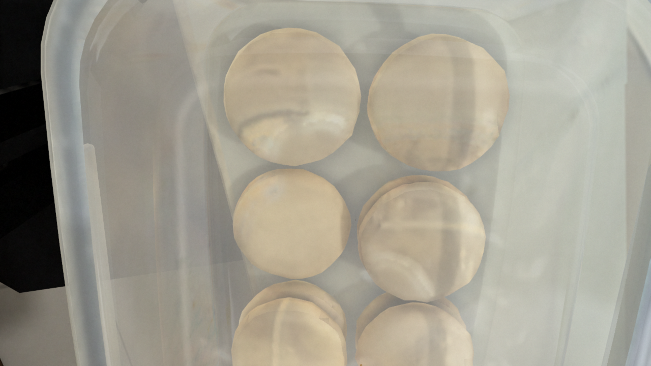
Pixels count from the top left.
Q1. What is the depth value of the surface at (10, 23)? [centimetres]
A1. 84.1 cm

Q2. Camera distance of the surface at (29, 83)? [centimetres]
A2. 74.8 cm

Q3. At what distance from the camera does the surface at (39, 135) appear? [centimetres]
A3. 90.0 cm

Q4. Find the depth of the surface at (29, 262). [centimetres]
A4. 98.0 cm

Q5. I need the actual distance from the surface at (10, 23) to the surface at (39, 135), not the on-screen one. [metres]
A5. 0.183 m

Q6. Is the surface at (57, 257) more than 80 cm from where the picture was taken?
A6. yes

